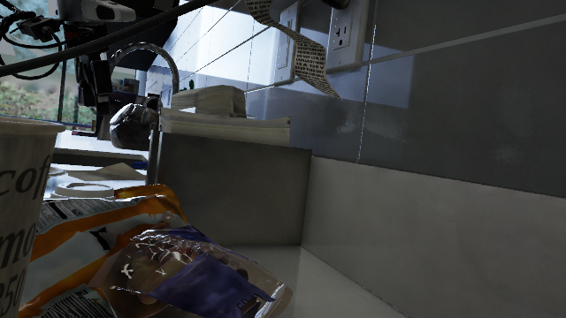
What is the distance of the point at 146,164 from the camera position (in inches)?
43.53

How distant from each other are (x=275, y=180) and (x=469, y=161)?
0.692ft

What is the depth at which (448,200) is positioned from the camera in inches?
10.33

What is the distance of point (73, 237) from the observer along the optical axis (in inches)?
8.73

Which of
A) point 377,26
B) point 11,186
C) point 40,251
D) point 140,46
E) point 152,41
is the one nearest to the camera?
point 11,186

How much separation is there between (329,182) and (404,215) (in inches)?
4.61

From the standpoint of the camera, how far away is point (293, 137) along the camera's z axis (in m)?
0.54

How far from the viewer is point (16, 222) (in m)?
0.11

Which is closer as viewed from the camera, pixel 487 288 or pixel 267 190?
pixel 487 288

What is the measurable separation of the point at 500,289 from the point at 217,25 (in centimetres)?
98.0

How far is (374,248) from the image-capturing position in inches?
12.99

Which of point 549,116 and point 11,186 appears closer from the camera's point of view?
point 11,186

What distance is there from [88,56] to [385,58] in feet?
1.90

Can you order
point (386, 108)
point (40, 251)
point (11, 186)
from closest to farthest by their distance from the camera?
point (11, 186), point (40, 251), point (386, 108)

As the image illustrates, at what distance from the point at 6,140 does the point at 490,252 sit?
238mm

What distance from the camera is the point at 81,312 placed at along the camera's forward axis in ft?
0.69

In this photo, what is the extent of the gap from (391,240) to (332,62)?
0.22 metres

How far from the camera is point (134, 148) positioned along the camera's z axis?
175.6 centimetres

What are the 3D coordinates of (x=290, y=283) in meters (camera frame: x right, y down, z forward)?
(0.006, 0.103, 0.331)

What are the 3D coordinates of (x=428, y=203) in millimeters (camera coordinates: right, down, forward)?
(102, 31, 279)

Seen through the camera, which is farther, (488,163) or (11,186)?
(488,163)

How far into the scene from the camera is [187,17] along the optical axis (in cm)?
157.8

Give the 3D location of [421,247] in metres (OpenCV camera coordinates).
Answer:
(0.098, 0.063, 0.281)
